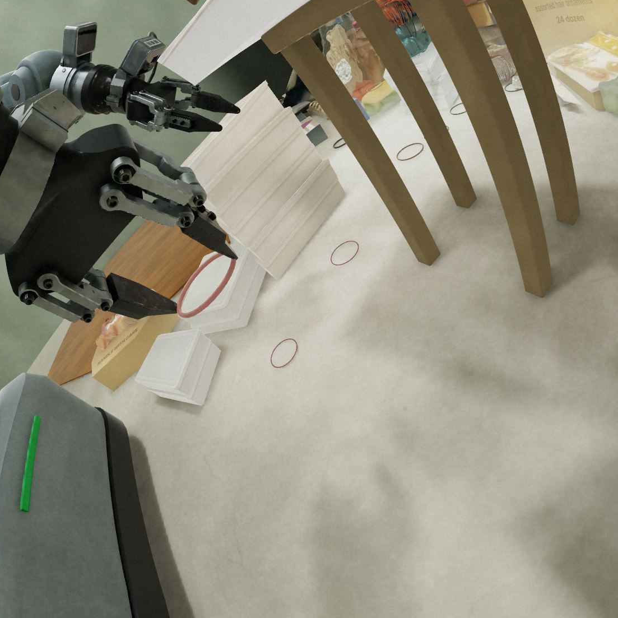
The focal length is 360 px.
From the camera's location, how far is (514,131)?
20.8 cm

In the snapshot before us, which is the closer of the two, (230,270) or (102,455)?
(230,270)

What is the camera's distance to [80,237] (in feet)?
0.45

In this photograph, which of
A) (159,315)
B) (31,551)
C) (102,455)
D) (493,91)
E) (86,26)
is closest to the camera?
(493,91)

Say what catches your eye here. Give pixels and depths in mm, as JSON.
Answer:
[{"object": "reddish bangle", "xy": [186, 287], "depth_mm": 252}]

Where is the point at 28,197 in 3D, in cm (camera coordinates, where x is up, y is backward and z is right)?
(3.8, -9.6, -9.8)

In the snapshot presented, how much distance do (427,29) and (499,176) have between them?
0.402ft

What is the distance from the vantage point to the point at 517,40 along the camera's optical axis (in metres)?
0.21

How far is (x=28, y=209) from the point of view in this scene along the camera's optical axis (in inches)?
3.85

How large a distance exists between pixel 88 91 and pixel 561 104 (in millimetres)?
728

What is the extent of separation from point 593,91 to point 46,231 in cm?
68.6

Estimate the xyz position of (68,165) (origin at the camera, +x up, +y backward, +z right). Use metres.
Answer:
(0.054, -0.110, -0.093)

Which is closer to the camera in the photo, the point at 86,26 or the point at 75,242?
the point at 75,242

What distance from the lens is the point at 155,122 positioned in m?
0.33

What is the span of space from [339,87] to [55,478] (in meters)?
0.52

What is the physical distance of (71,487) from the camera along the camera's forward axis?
0.33 metres

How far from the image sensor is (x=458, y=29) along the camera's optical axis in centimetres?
15.6

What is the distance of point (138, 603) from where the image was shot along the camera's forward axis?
25.1cm
